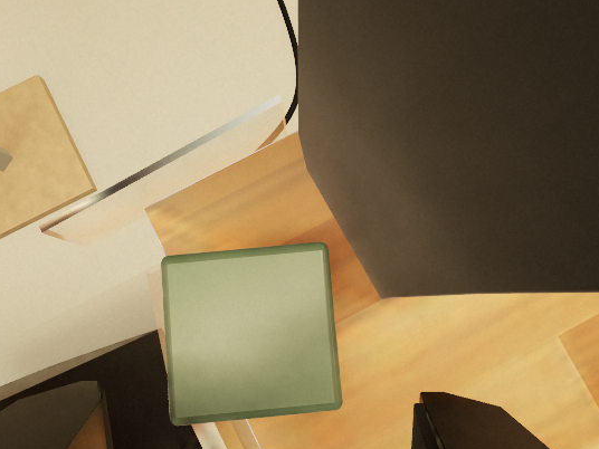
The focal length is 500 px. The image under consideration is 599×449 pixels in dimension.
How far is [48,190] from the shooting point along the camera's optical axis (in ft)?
2.229

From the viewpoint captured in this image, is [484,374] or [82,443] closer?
[82,443]

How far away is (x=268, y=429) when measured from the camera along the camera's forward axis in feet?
0.448

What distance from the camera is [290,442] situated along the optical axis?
0.447 feet

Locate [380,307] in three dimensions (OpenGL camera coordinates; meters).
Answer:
(0.023, -0.023, -0.140)

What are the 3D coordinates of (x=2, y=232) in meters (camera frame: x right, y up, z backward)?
(-0.392, -0.011, -0.674)

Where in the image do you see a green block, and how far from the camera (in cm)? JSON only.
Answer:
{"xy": [222, 369], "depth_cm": 8.5}

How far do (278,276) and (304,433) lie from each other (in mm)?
69

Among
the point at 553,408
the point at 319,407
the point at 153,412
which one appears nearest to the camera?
the point at 319,407

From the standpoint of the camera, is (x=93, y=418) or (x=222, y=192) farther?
(x=222, y=192)

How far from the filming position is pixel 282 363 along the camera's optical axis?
0.085 m

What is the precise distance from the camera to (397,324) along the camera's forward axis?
139 mm

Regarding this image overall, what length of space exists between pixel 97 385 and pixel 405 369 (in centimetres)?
9.1

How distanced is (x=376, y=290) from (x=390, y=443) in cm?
4.2

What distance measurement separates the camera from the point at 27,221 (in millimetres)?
677

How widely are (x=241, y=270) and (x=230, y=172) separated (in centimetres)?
6.4

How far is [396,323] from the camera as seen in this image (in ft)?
0.458

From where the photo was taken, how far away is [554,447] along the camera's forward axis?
135mm
